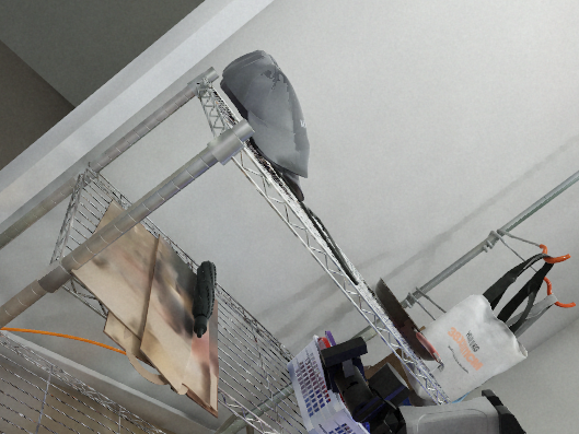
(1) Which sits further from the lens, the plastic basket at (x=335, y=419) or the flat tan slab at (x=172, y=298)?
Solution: The plastic basket.
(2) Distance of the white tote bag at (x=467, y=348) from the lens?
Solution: About 1.41m.
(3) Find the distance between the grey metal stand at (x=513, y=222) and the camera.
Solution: About 1.67m.
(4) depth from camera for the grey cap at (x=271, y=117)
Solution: About 0.73m.
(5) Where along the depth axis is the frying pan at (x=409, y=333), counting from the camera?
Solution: About 1.12m.
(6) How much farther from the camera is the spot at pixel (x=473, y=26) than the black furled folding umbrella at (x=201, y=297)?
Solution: About 0.43m.
